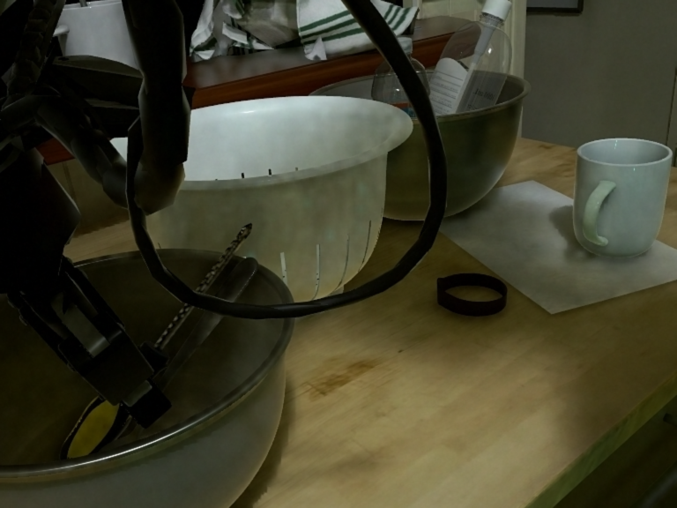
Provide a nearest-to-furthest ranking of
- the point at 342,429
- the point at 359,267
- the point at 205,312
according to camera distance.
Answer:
the point at 205,312 < the point at 342,429 < the point at 359,267

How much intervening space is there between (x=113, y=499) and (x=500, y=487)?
22.1 cm

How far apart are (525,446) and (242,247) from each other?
0.793ft

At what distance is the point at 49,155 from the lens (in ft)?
2.167

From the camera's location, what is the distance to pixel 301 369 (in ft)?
1.687

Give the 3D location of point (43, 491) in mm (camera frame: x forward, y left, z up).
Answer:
(281, 127, -102)

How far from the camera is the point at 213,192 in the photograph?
0.468m

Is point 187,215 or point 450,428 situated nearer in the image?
point 450,428

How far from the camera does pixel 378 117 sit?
600mm

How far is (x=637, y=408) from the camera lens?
0.442 m

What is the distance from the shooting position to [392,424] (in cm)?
44.7

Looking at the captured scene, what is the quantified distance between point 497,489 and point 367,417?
0.340ft

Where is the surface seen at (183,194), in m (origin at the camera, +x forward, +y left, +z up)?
(0.477, 0.113, 0.043)

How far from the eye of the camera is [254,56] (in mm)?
938

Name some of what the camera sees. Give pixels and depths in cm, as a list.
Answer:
- cup (626,225): 60.2 cm
- black ring (494,306): 55.7 cm

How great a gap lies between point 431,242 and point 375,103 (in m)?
0.417

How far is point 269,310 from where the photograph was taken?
243mm

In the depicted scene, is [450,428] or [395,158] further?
[395,158]
